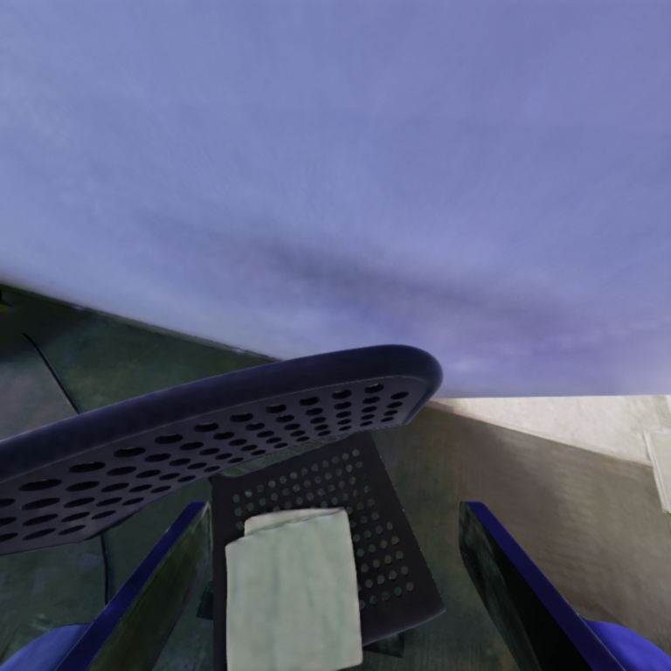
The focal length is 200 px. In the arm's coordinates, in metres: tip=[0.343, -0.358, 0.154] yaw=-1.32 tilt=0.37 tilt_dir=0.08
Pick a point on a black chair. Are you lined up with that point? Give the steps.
Black chair: pixel (33, 451)
Where the gripper would land: (327, 437)
Gap right in the image ≈ -0.152 m
Gap up in the image ≈ 0.013 m (measured in the arm's xy plane; from this camera angle, the point appears below the landing spot)
Image right, in the arm's axes = (cos(yaw), sin(yaw)) = (cos(-1.32), sin(-1.32)) = (0.248, -0.969)
Image up, in the arm's axes = (-sin(yaw), cos(yaw)) = (0.969, 0.248)
Move = gap right × image right + gap up × image up = -0.152 × (0.248, -0.969) + 0.013 × (0.969, 0.248) = (-0.025, 0.151) m
Target = tip + move = (0.343, -0.358) + (-0.025, 0.151) = (0.318, -0.207) m
Distance to move = √((-0.025)² + 0.151²) = 0.153 m
Lined up (within 0.02 m)? 0.153 ≥ 0.02, so no
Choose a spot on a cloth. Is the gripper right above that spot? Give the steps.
Cloth: pixel (314, 595)
Where the gripper would land: (327, 437)
Gap right in the image ≈ -0.011 m
Gap up in the image ≈ -0.265 m
Image right, in the arm's axes = (cos(yaw), sin(yaw)) = (cos(-1.32), sin(-1.32)) = (0.248, -0.969)
Image up, in the arm's axes = (-sin(yaw), cos(yaw)) = (0.969, 0.248)
Move = gap right × image right + gap up × image up = -0.011 × (0.248, -0.969) + (-0.265) × (0.969, 0.248) = (-0.260, -0.055) m
Target = tip + move = (0.343, -0.358) + (-0.260, -0.055) = (0.083, -0.413) m
Distance to move = √((-0.260)² + (-0.055)²) = 0.266 m
Lined up (within 0.02 m)? 0.266 ≥ 0.02, so no
